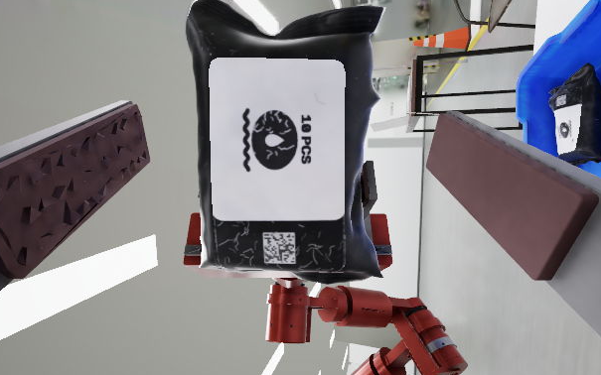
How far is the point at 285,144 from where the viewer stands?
0.115 metres

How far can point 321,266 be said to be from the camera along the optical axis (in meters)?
0.120

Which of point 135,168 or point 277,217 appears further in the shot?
point 277,217

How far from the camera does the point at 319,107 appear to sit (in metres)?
0.115

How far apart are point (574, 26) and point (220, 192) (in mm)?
475

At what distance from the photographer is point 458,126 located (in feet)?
0.271

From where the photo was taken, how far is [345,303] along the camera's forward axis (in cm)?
42.8

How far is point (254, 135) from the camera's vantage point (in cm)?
11.5

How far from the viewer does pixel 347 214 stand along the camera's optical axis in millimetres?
120

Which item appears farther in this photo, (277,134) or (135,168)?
(277,134)

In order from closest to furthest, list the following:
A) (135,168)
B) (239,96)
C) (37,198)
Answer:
(37,198) → (135,168) → (239,96)

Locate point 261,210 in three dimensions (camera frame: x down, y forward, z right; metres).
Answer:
(0.009, 0.118, -0.016)

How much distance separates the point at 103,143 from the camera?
7.5cm

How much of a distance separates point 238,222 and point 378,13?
0.349ft

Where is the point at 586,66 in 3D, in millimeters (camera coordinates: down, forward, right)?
(-162, 387, 385)

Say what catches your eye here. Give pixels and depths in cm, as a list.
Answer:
- black packet [295,76]: 11.4 cm

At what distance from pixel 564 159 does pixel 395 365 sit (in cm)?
43.9

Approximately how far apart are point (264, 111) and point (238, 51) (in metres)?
0.026
